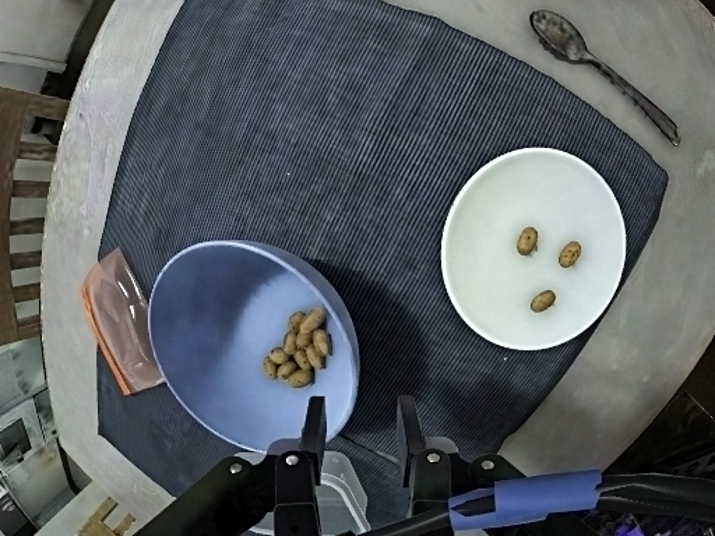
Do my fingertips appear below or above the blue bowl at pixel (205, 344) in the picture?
below
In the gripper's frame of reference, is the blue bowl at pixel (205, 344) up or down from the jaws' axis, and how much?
16 millimeters down
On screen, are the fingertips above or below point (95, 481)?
above
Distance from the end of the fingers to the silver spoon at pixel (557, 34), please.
approx. 278 millimeters
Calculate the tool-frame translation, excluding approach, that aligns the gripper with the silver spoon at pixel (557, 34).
143 millimeters right, 226 millimeters up
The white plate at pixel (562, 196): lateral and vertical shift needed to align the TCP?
135 millimeters right, 103 millimeters up
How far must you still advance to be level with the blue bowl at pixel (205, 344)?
approx. 98 millimeters
